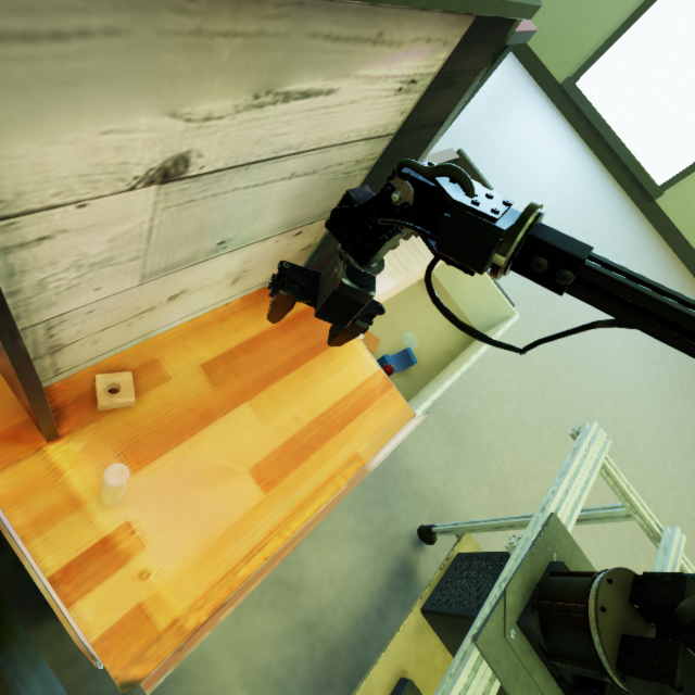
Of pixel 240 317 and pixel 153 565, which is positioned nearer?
pixel 153 565

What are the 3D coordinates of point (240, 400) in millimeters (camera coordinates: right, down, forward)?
(-115, 57, 452)

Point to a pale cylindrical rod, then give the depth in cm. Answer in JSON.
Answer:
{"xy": [113, 489], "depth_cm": 27.4}

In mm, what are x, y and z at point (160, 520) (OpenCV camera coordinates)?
(-166, 154, 372)

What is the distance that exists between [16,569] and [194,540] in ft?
1.881

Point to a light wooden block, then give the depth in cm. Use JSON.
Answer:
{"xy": [112, 401], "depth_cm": 37.7}

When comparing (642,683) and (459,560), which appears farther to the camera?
(459,560)

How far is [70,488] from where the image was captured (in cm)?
35.1

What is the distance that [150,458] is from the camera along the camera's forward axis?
38.8 cm

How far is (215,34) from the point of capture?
18.2 centimetres

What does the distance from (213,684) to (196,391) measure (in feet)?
2.205

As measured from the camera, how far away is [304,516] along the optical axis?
0.433 m

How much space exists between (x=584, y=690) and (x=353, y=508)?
68.9 cm

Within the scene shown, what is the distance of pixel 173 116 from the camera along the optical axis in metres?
0.206

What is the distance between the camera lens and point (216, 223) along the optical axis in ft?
1.051

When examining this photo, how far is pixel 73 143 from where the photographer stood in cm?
18.3

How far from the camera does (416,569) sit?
1.051 m

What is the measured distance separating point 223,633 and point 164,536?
0.591 metres
